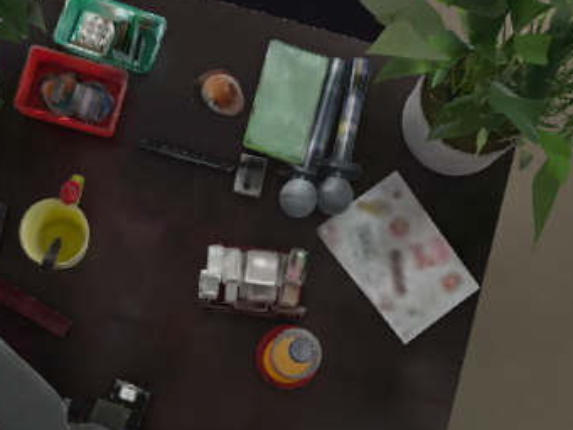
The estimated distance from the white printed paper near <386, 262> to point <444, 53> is 0.4 m.
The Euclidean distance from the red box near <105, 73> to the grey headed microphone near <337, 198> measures 0.4 m.
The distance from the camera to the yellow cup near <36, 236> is 1.7 m.
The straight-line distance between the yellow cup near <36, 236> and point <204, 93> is 0.3 m.
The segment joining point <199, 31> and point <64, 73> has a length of 0.2 m.
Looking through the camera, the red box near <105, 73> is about 1.8 m away.
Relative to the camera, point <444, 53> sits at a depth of 1.5 m.
